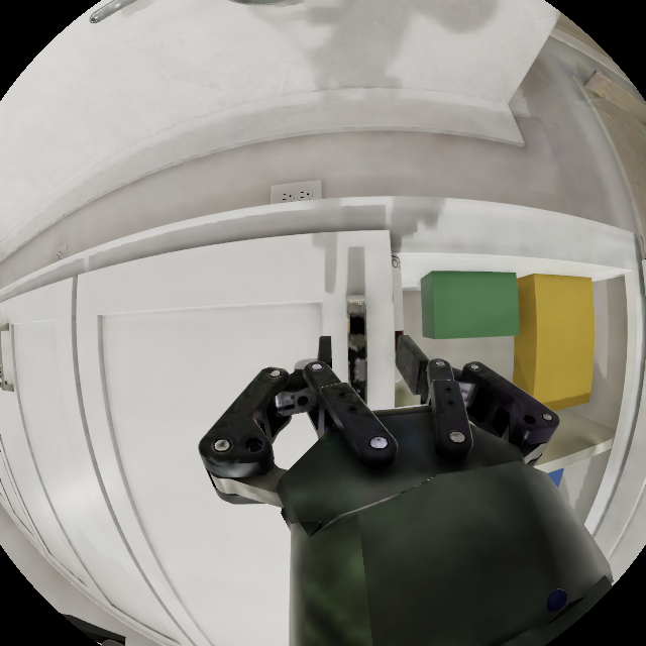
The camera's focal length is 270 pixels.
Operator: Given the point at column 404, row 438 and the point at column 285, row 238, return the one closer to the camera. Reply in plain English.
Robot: Of the point at column 404, row 438 and the point at column 285, row 238, the lower depth value goes to the point at column 404, row 438.
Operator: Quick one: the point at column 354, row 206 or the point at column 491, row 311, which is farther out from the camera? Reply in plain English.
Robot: Of the point at column 491, row 311 and the point at column 354, row 206, the one farther from the camera is the point at column 491, row 311.
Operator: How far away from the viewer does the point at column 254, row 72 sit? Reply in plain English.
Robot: The distance between the lens and the point at column 254, row 72 is 0.430 m.
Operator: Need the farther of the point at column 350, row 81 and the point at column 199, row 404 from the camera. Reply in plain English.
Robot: Of the point at column 350, row 81 and the point at column 199, row 404, the one farther from the camera is the point at column 350, row 81.
